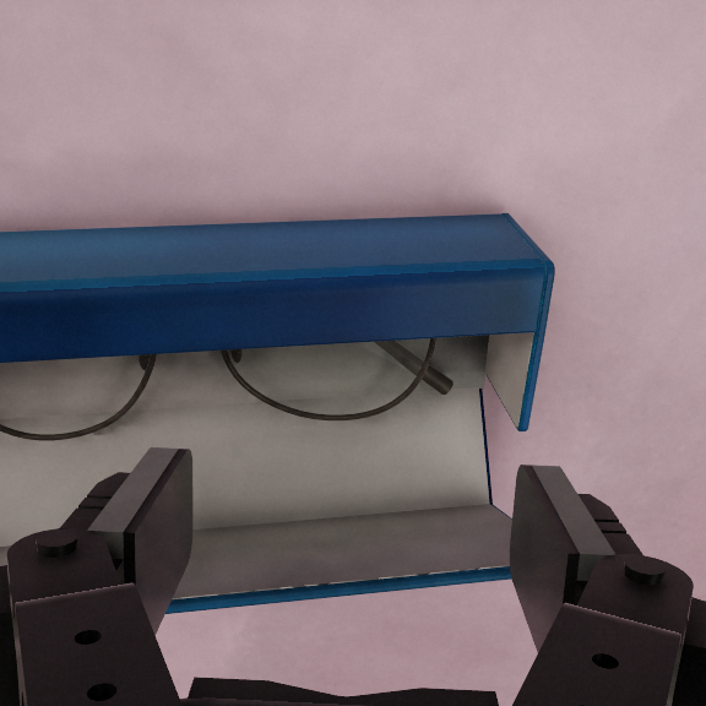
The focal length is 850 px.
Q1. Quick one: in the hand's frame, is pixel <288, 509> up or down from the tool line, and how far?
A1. 29mm down.

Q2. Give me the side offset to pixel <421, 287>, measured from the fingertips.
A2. 14mm right.

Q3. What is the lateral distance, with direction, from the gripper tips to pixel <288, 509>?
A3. 18mm left.

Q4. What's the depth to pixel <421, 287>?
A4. Roughly 183mm.

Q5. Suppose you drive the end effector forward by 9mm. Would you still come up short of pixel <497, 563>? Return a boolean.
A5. True

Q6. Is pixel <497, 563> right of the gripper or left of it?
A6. Right.

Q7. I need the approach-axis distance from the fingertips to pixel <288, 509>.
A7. Roughly 66mm.

